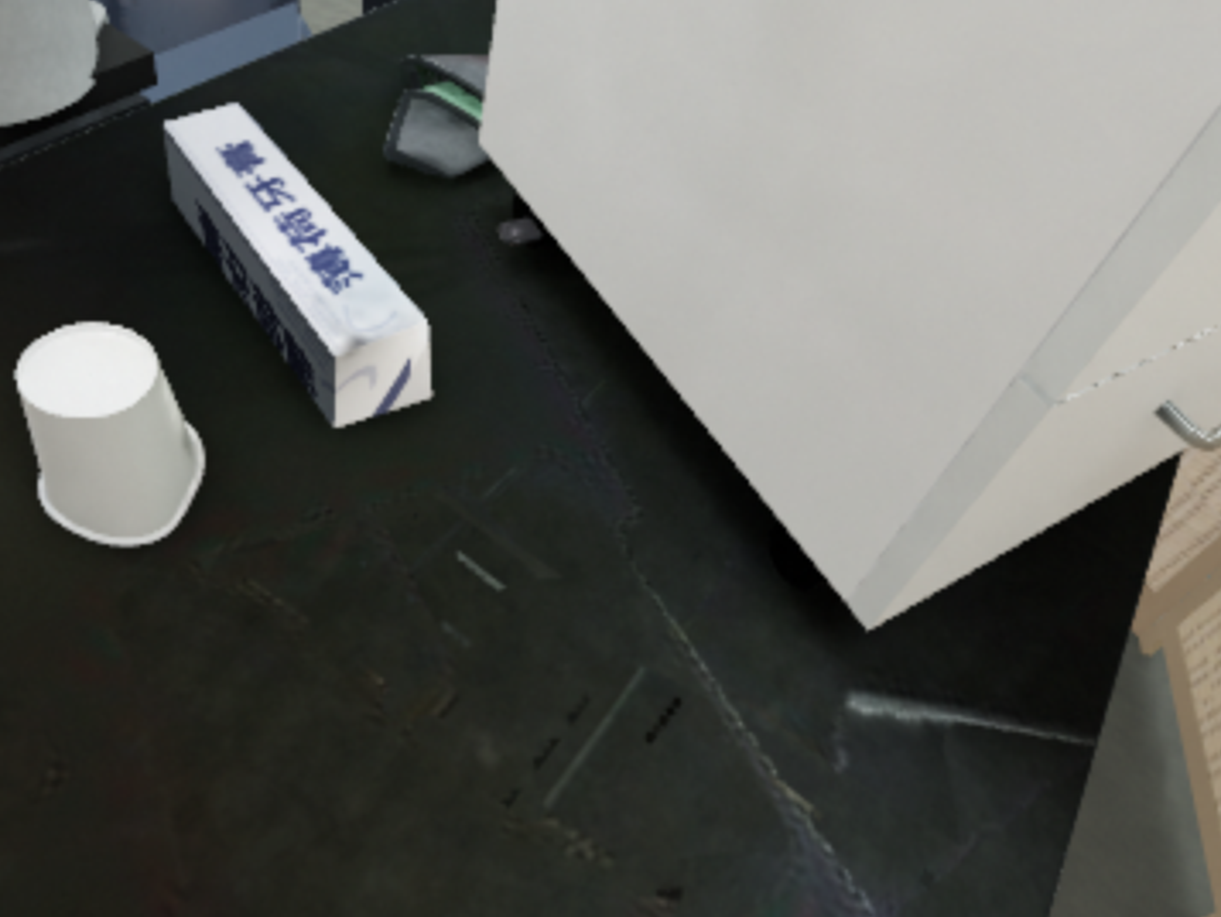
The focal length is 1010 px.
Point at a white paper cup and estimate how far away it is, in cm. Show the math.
Location: (121, 402)
Edge pixels: (92, 321), (134, 543)
Apparent size = √((134 − 92)² + (543 − 321)²) = 226 px
True size ≈ 10.3 cm
Depth = focal length × true size / apparent size = 1010 × 10.3 / 226 = 46.0 cm
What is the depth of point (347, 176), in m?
0.67
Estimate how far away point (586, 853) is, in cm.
42.3
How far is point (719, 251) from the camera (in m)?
0.48
